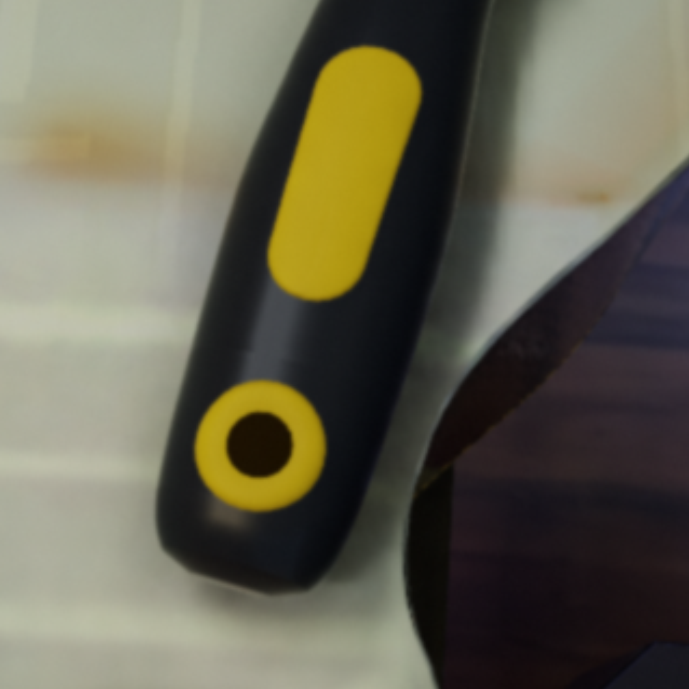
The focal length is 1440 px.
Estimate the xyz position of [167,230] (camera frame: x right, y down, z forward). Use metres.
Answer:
(-0.024, -0.015, 0.191)

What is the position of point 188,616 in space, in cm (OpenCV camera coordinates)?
(-1.9, 3.4, 17.6)

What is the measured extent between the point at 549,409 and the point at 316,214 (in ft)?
3.605

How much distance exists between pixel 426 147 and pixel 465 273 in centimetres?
2.4

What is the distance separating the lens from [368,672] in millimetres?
175

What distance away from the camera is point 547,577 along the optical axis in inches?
47.31

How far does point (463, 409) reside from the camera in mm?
235

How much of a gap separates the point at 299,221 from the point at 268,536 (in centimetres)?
3.7

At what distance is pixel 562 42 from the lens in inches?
8.04

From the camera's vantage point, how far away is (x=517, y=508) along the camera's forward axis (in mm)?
1219

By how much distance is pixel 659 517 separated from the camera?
1.226 metres

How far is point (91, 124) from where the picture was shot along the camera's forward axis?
195mm

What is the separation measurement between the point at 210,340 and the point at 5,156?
0.047 meters

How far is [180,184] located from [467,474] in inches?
41.26

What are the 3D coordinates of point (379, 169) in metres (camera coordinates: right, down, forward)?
(0.004, -0.021, 0.170)

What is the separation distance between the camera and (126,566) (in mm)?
177

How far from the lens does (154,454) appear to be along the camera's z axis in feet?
0.596
